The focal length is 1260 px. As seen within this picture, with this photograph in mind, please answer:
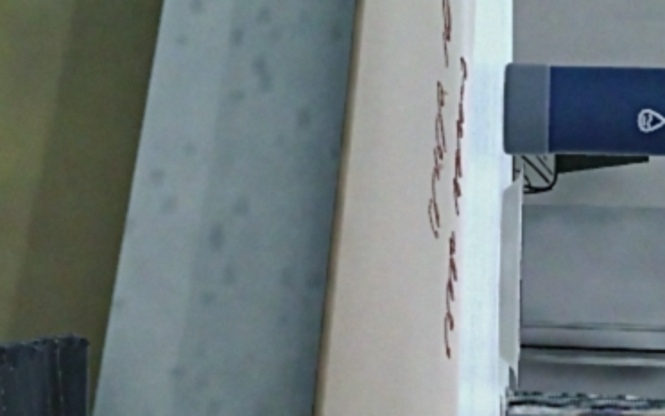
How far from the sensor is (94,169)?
21.4 centimetres

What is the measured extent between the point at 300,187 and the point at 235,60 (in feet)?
0.078

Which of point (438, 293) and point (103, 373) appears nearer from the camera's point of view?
point (103, 373)

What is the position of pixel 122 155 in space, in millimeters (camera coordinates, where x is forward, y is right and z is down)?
(215, -35, -9)

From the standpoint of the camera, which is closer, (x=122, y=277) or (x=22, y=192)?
(x=122, y=277)

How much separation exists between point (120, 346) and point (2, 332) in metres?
0.040

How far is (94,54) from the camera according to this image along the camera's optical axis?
22.3 cm

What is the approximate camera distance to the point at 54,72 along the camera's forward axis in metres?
0.223

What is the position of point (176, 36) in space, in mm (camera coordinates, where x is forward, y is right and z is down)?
(191, -24, -26)

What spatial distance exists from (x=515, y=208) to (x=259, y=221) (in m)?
1.023

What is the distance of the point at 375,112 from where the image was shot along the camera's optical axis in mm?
168

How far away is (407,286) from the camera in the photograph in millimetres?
202

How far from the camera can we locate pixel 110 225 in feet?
0.688

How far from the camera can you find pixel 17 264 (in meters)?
0.209

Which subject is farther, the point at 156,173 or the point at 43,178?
the point at 43,178

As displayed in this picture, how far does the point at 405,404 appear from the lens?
0.200 m
